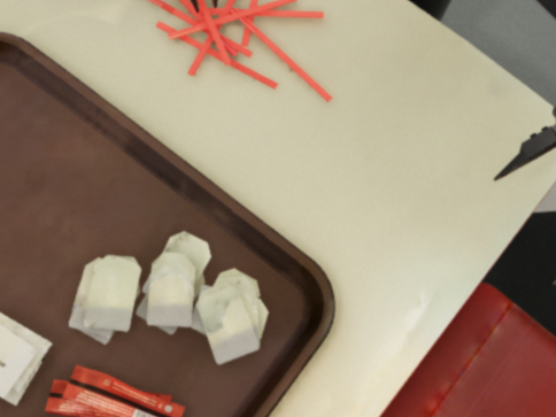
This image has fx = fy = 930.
How big is the tea bag near (231, 336) along its longest side? Report lengths in cm.
Maybe 6.1cm.
Before I do anything, I need to know how wide the tea bag near (231, 336) is. Report lengths in cm.
3.6cm, roughly.
